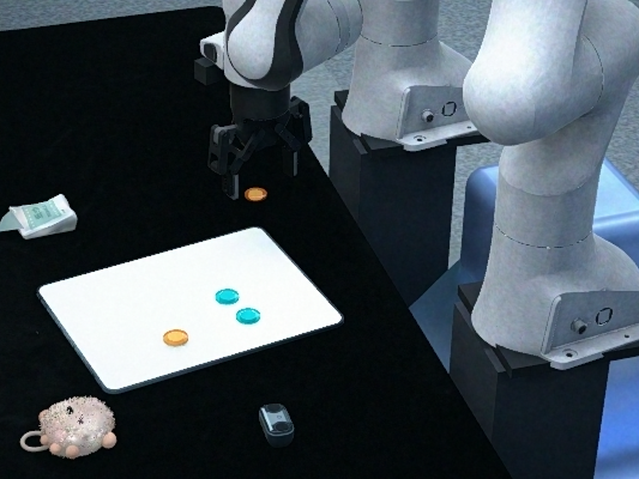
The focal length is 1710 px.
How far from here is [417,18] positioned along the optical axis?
225.2 cm

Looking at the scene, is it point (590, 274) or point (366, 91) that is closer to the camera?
point (590, 274)

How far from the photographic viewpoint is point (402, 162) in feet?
7.714

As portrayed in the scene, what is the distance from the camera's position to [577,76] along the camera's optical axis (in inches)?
68.54

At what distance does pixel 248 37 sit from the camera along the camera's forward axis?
191.5 centimetres

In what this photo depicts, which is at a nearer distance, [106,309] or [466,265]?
[106,309]

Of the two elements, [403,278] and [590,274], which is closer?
[590,274]

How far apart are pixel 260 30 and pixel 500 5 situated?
0.298 m

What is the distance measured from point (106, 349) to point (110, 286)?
12.3 cm

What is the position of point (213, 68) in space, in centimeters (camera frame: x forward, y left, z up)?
(213.2, 13.2, 21.3)

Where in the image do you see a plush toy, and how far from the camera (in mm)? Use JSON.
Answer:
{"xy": [65, 435], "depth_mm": 1773}

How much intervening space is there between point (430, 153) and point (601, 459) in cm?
48.3

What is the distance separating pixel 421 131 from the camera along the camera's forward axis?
2338 millimetres

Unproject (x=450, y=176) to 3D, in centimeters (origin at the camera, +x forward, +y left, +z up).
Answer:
(238.9, -18.3, 8.8)

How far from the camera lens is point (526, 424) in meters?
1.984

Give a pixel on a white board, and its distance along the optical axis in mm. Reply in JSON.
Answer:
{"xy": [156, 303], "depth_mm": 2012}

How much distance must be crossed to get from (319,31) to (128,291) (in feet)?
1.262

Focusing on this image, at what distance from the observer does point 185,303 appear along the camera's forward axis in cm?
201.3

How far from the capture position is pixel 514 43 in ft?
5.649
